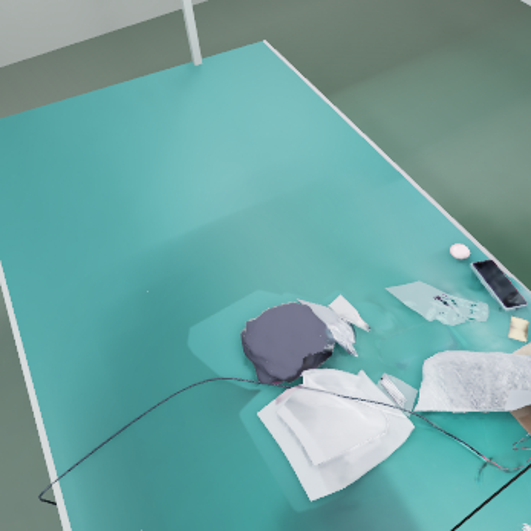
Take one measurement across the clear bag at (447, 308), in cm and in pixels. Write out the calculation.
Actual size ~ 25.7 cm
Edges: (385, 288), (484, 321)
Apparent size = sqrt((484 - 385)**2 + (321 - 288)**2) = 104 px
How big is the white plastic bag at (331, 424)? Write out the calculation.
Actual size ~ 25.5 cm
Edges: (286, 457), (379, 390)
Apparent size = sqrt((379 - 286)**2 + (457 - 390)**2) = 115 px
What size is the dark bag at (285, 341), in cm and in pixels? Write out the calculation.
Actual size ~ 19.8 cm
Edges: (251, 361), (322, 321)
Apparent size = sqrt((322 - 251)**2 + (361 - 321)**2) = 81 px
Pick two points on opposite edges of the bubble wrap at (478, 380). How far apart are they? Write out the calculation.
Actual size ~ 13.7 cm
Edges: (478, 351), (478, 411)
Apparent size = 411 - 351 = 60 px
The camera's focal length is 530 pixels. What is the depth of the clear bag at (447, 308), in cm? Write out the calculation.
Depth = focal length * actual size / apparent size = 530 * 25.7 / 104 = 131.0 cm
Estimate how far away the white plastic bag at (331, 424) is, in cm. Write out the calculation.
Depth = focal length * actual size / apparent size = 530 * 25.5 / 115 = 117.5 cm
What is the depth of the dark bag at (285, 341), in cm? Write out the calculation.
Depth = focal length * actual size / apparent size = 530 * 19.8 / 81 = 129.6 cm
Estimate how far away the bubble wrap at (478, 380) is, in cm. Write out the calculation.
Depth = focal length * actual size / apparent size = 530 * 13.7 / 60 = 121.0 cm
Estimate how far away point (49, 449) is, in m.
1.145
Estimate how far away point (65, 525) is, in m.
1.047
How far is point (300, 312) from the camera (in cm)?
129.5
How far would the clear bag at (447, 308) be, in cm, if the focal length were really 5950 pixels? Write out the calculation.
Depth = focal length * actual size / apparent size = 5950 * 25.7 / 104 = 1470.3 cm
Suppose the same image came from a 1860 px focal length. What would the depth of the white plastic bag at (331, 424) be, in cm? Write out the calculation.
Depth = focal length * actual size / apparent size = 1860 * 25.5 / 115 = 412.4 cm
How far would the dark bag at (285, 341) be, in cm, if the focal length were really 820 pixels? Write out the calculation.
Depth = focal length * actual size / apparent size = 820 * 19.8 / 81 = 200.4 cm
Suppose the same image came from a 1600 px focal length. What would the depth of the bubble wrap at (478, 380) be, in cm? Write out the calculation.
Depth = focal length * actual size / apparent size = 1600 * 13.7 / 60 = 365.3 cm
